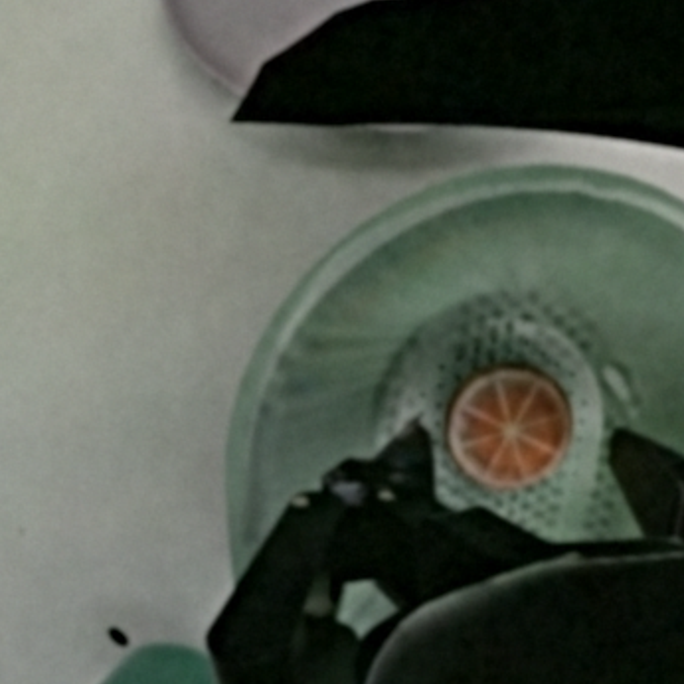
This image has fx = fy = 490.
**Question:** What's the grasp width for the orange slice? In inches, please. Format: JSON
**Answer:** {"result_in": 2}

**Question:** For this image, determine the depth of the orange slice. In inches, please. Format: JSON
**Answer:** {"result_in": 8}

